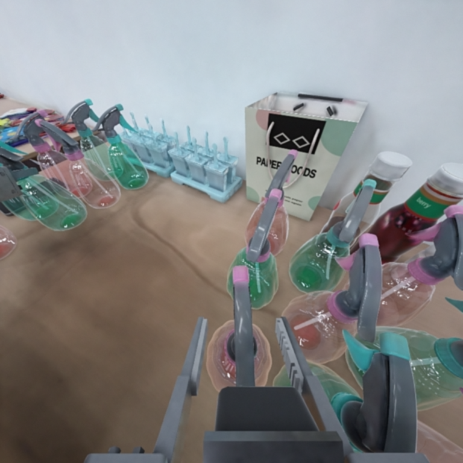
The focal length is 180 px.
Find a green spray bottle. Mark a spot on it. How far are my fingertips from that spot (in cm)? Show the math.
Where the fingertips would meet: pixel (242, 324), depth ≈ 13.4 cm
Green spray bottle: pixel (130, 176), depth ≈ 48.9 cm
Forward = object depth - fingertip depth = 48.9 - 13.4 = 35.5 cm
Right of the fingertips ≈ -28.6 cm
Down from the fingertips ≈ -22.2 cm
Total distance = sqrt(forward^2 + right^2 + down^2) = sqrt(35.5^2 + (-28.6)^2 + (-22.2)^2) = 50.7 cm
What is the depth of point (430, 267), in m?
0.20
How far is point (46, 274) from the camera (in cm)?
35.8
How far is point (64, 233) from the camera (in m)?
0.43
